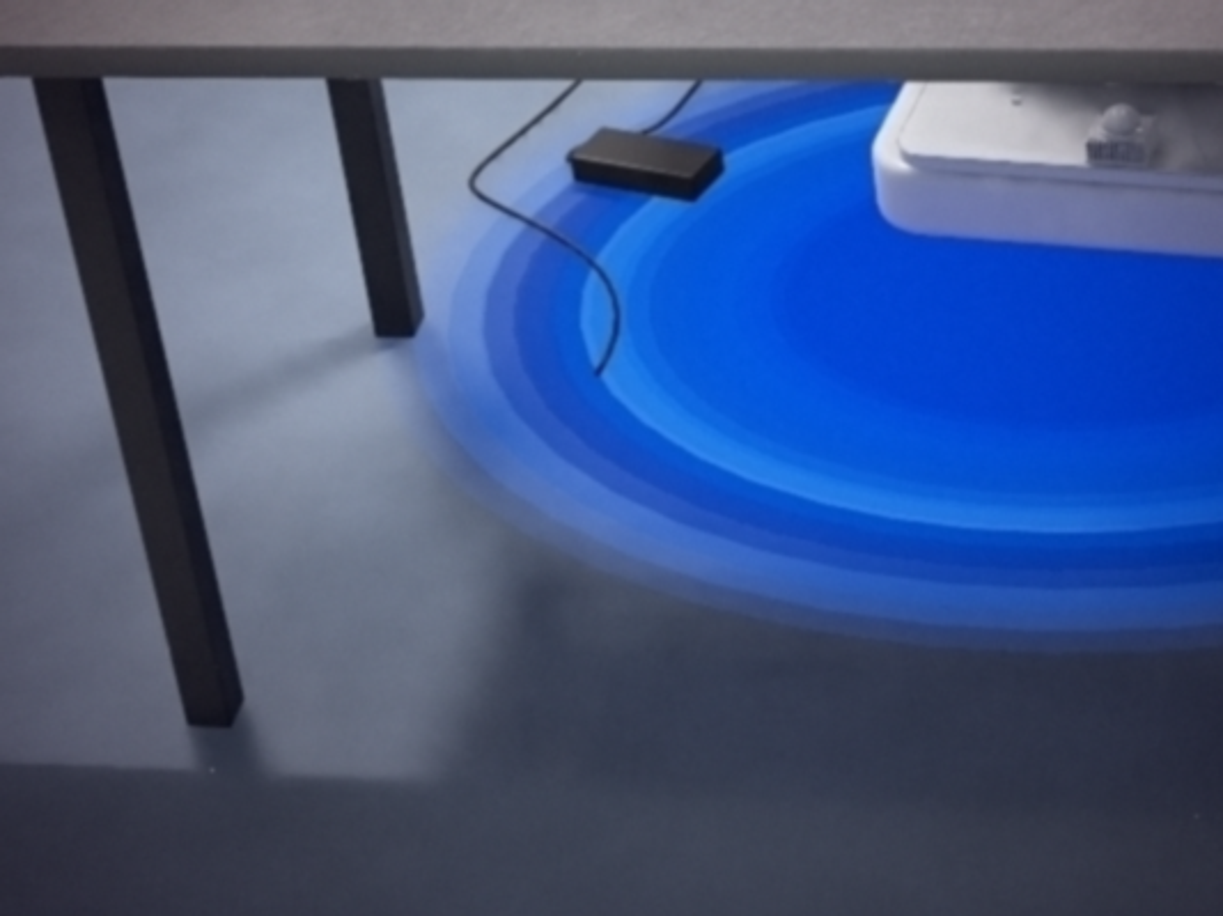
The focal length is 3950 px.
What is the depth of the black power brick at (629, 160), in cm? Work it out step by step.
Actual size: about 16.7 cm
Edge pixels: (574, 151), (718, 176)
Size in pixels = sqrt((718 - 574)^2 + (176 - 151)^2) = 146 px
Depth = focal length * actual size / size in pixels = 3950 * 16.7 / 146 = 451.8 cm
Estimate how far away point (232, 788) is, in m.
3.632
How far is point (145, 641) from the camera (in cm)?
383.2
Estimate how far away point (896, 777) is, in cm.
354.2
